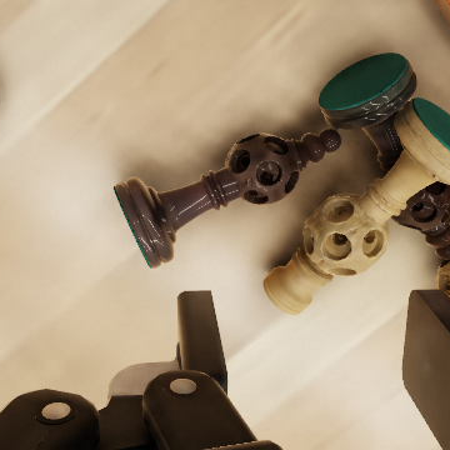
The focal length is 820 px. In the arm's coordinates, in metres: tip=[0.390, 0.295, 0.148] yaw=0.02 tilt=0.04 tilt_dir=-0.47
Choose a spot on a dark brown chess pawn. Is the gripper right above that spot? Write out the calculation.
Dark brown chess pawn: pixel (369, 91)
Where the gripper would land: (246, 199)
Offset right in the image ≈ 0.033 m
Offset up in the image ≈ 0.034 m
Image right, in the arm's axes = (cos(yaw), sin(yaw)) = (cos(0.02), sin(0.02)) = (1.000, 0.020)
Image up, in the arm's axes = (-sin(yaw), cos(yaw)) = (-0.020, 1.000)
Move = offset right × image right + offset up × image up = 0.033 × (1.000, 0.020) + 0.034 × (-0.020, 1.000) = (0.032, 0.035) m
New position = tip + move = (0.390, 0.295) + (0.032, 0.035) = (0.422, 0.330) m
Distance to move = √(0.032² + 0.035²) = 0.047 m
Lined up (within 0.02 m)? 0.047 ≥ 0.02, so no
